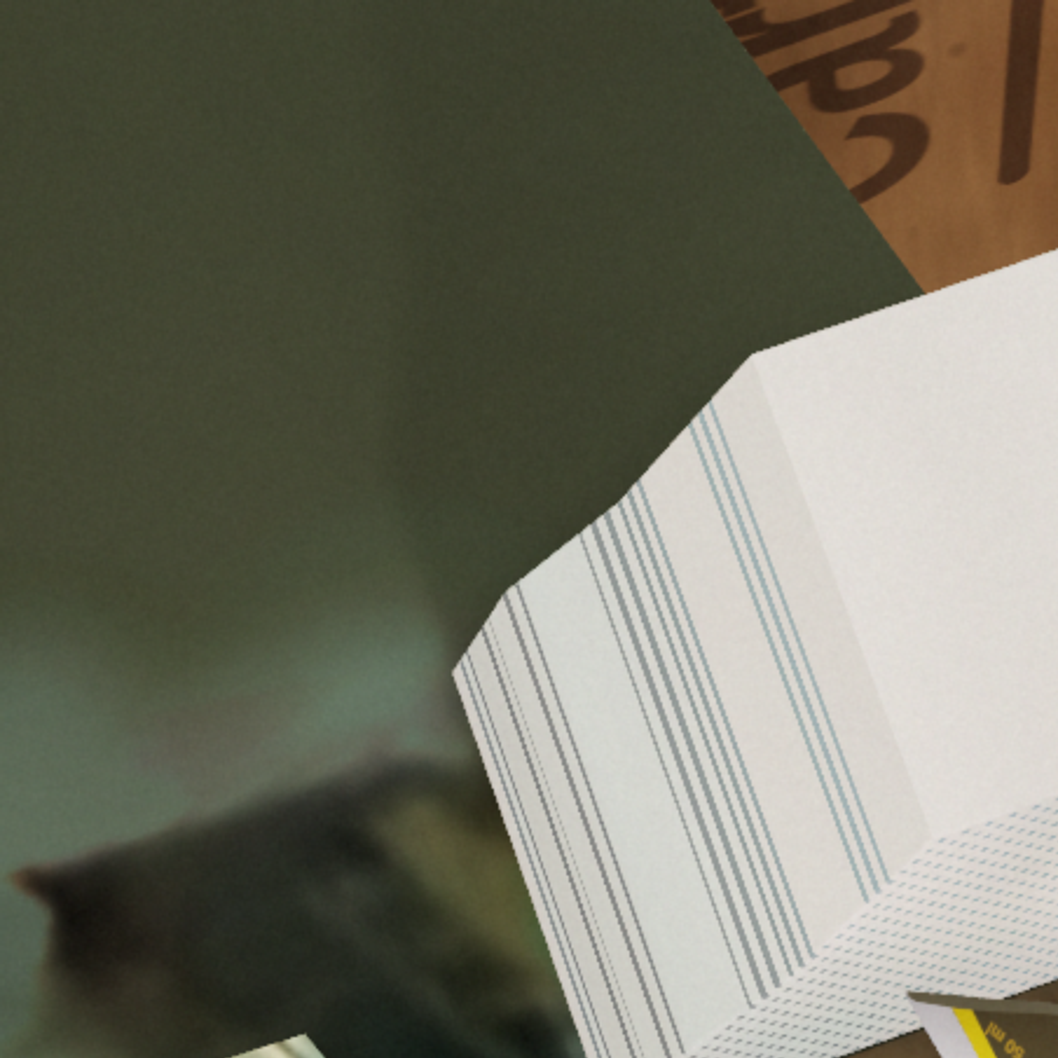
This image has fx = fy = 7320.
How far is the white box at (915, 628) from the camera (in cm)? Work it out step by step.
Actual span ≈ 15.9 cm
Edges: (811, 334), (1042, 983)
Span in the image = √((1042 − 811)² + (983 − 334)²) = 689 px
Depth = focal length × actual span / span in the image = 7320 × 15.9 / 689 = 168.9 cm
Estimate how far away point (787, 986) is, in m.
1.618
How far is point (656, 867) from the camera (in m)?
1.644
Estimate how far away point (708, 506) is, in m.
1.634
